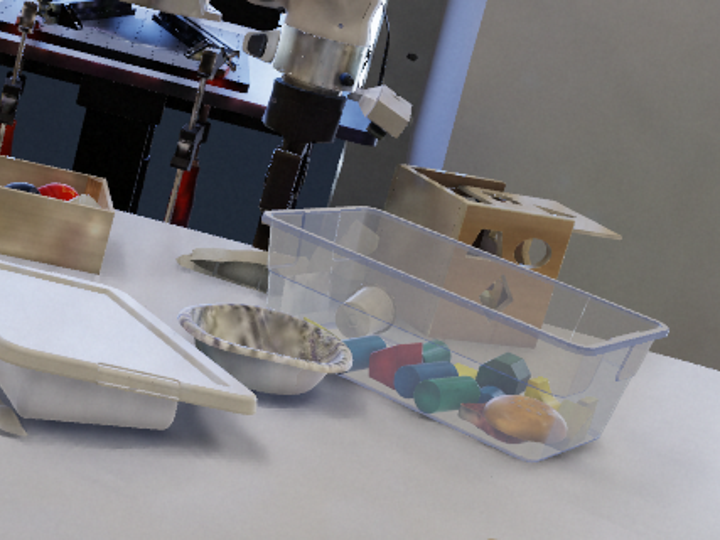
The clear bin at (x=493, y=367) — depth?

Looks like 1.36 meters.

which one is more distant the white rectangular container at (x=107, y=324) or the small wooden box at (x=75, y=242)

It's the small wooden box.

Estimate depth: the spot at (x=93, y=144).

It's 1.91 meters away.

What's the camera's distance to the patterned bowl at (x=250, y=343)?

Depth: 1.44 meters.

